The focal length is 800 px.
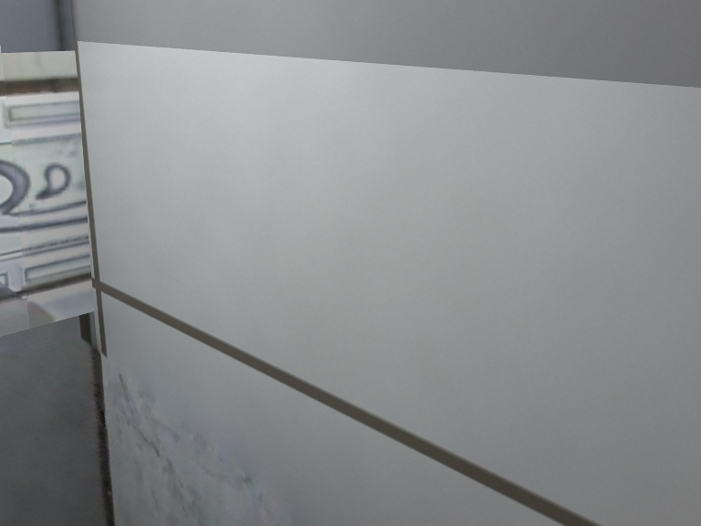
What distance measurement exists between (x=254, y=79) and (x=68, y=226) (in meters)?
0.146

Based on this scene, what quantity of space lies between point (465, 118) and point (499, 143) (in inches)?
0.47

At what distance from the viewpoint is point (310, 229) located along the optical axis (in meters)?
0.252

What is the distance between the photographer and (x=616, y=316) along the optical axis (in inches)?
7.13

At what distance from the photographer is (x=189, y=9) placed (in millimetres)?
273

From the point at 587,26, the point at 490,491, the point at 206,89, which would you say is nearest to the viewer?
the point at 587,26

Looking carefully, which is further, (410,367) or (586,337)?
(410,367)

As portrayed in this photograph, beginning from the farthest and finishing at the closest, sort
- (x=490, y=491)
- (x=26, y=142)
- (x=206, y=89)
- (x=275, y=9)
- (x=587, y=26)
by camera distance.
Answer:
(x=26, y=142) > (x=206, y=89) > (x=275, y=9) > (x=490, y=491) > (x=587, y=26)

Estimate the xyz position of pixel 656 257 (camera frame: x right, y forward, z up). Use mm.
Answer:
(66, 171, 1)

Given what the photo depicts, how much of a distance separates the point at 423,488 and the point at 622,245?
103mm

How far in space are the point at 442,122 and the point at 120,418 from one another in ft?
0.817

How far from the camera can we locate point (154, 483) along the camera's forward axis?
1.217 feet

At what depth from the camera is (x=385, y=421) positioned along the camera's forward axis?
9.67 inches

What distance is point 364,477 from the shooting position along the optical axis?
259mm

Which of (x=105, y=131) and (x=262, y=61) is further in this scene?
(x=105, y=131)

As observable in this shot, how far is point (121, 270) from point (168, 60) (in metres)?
0.104

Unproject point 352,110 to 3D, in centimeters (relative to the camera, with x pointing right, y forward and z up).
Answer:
(0.1, 22.7, 4.4)

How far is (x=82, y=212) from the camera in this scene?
360 millimetres

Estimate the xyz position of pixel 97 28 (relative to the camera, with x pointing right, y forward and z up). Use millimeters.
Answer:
(-102, 321, 94)

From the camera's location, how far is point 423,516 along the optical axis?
0.794ft

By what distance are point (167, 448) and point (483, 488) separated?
0.179 meters

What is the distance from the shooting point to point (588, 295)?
185mm
